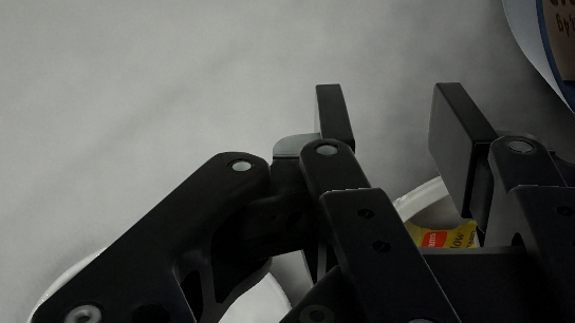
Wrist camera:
Give me the range from the camera to the spot at pixel (360, 2). A rough figure will do. The camera is separated from the spot at pixel (360, 2) by 25 centimetres.
How distant is the spot at pixel (53, 222) from the spot at pixel (200, 144)? A rough figure will do. From the spot at pixel (200, 144) to the spot at pixel (53, 222) it is 7 centimetres.
Say whether the spot at pixel (267, 290) is located less than 10 centimetres from the camera that shot this. (Y/N) N.
Does the spot at pixel (20, 70) lie beyond 40 centimetres of the camera? (Y/N) N.
Please report the distance between the lens and the spot at pixel (367, 163). A rough figure will do. In this image, the depth of the spot at pixel (367, 163) is roughly 27 centimetres.
Please report the distance between the lens and the spot at pixel (200, 144). A rough figure will do. In this image, the depth of the spot at pixel (200, 144) is roughly 25 centimetres.
Not the pixel distance, the real one: how far is the spot at pixel (267, 290) from the spot at pixel (367, 163)? A rough figure will do. The distance separating the spot at pixel (267, 290) and the spot at pixel (367, 163) is roughly 7 centimetres.
